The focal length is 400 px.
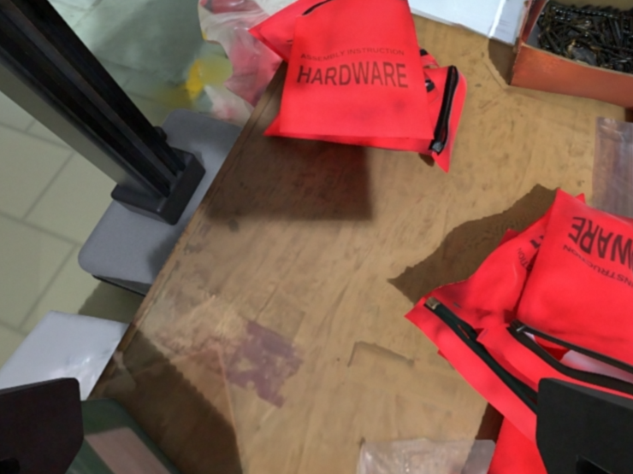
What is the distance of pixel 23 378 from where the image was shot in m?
0.707

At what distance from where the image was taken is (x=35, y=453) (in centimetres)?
7.7

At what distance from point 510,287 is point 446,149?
13.4cm

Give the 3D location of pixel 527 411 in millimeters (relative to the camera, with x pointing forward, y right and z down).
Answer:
(231, 123, 101)

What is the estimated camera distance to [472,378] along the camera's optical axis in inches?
9.84

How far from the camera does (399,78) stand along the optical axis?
1.058ft

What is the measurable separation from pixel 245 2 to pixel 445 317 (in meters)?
0.926

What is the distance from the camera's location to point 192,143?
1.048m

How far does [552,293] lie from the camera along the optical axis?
0.854 ft

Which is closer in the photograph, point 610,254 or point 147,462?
point 610,254

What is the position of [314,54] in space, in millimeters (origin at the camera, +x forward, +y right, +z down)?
(340, -1, -159)

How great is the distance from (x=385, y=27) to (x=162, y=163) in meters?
0.653

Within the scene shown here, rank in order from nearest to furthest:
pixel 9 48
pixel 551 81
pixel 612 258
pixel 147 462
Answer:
1. pixel 612 258
2. pixel 147 462
3. pixel 551 81
4. pixel 9 48

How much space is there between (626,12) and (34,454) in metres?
0.575

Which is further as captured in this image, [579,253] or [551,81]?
[551,81]

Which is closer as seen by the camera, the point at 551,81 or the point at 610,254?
the point at 610,254

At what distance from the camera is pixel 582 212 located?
29.2cm

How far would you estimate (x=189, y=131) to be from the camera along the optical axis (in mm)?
1061

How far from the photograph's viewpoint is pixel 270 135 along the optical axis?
0.392 metres

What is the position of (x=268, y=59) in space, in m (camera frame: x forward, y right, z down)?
(0.865, -0.103, -0.389)

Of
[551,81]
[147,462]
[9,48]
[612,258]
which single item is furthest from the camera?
[9,48]

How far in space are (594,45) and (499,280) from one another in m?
0.317

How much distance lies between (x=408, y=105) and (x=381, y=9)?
10.3cm
